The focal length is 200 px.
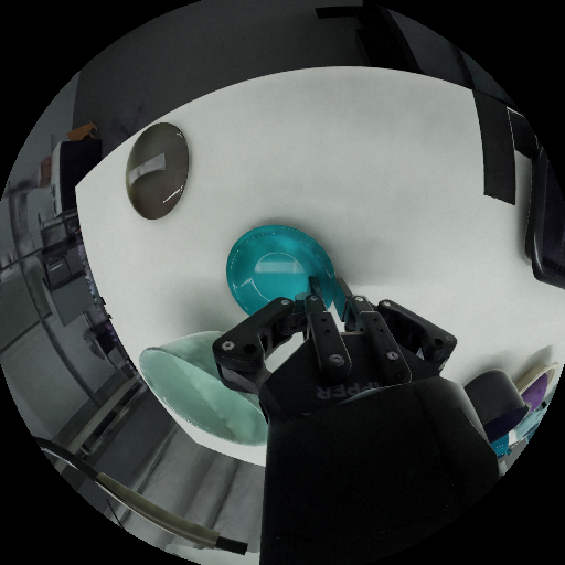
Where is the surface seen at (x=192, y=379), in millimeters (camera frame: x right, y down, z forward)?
(-126, 136, 243)

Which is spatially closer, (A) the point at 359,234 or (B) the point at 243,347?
(B) the point at 243,347

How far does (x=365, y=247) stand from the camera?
155mm

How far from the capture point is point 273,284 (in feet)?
0.608

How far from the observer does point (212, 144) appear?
0.485 feet

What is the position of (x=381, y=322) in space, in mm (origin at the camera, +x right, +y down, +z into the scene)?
(50, 20, 93)

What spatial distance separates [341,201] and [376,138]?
0.061 meters

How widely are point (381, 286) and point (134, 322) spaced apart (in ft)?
1.297

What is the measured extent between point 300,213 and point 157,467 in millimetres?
1208

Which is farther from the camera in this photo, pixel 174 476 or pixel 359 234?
pixel 174 476

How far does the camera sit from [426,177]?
0.382 feet

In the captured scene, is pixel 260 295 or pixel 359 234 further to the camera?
pixel 260 295

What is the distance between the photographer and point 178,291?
0.231 m

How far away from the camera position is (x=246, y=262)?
18.0 centimetres

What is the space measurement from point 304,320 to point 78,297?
1.906m

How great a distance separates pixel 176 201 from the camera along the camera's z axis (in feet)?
0.575

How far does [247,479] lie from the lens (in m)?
0.544
